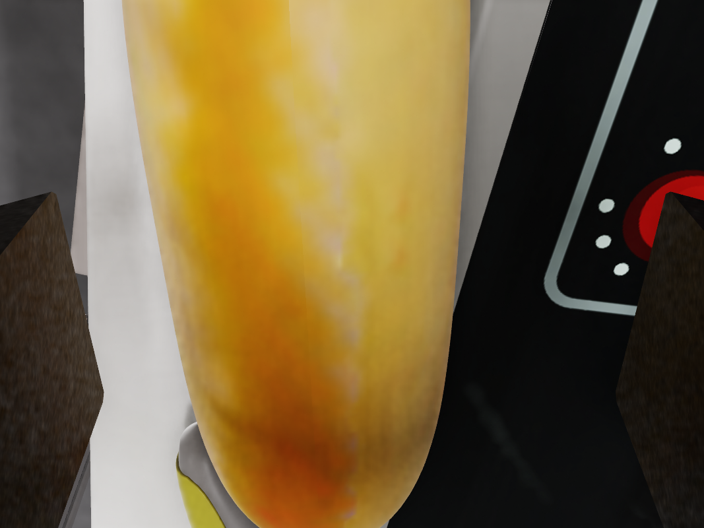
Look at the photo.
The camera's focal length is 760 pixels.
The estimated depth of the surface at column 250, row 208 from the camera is 73 millimeters.
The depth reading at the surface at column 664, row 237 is 70 millimeters.
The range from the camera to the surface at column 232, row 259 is 77 millimeters.
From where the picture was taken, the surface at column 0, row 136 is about 660 millimeters away.
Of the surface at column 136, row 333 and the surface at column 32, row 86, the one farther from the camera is the surface at column 32, row 86.
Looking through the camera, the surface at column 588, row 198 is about 108 millimeters away.
